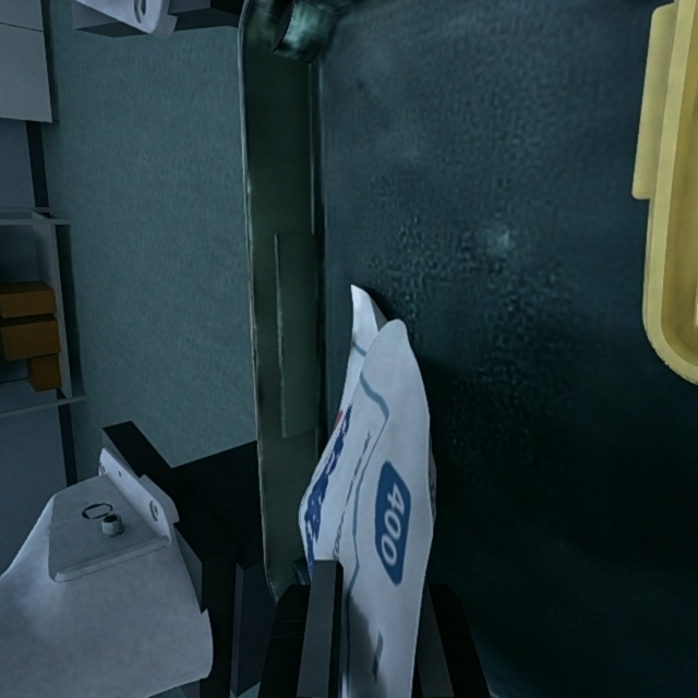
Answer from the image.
Of the spot at (x=302, y=660) and the spot at (x=303, y=434), the one in front from the camera's view is the spot at (x=302, y=660).
Seen from the camera, the spot at (x=276, y=542) lies at a depth of 10.3 inches.
The camera is separated from the spot at (x=479, y=346) by 7.2 inches.
